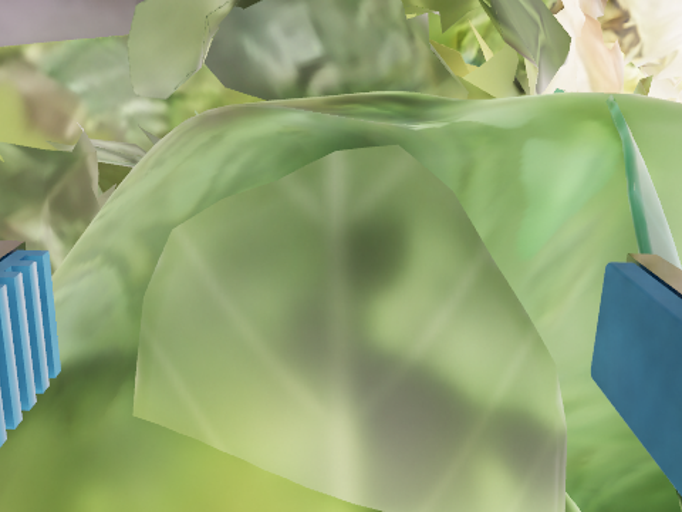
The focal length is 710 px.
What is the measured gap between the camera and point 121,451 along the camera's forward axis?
9.1 centimetres

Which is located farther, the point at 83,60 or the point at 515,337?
the point at 83,60

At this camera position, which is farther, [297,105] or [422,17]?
[422,17]

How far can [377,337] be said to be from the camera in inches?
3.45

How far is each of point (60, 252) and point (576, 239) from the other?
0.359ft

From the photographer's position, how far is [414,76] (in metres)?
0.182

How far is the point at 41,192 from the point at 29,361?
0.079 metres

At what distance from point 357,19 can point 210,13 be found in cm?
3.5

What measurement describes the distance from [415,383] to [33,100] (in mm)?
157

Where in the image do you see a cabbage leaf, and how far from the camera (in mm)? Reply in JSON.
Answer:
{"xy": [351, 374], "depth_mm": 88}

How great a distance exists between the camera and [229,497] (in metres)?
0.087

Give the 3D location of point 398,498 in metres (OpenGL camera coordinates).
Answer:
(0.007, -0.030, -0.089)

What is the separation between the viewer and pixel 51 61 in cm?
19.8

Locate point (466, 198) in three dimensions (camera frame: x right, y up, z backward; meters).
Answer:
(0.022, 0.010, -0.127)

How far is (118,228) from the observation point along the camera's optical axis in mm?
116

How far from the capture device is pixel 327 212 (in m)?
0.088

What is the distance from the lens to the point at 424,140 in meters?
0.125
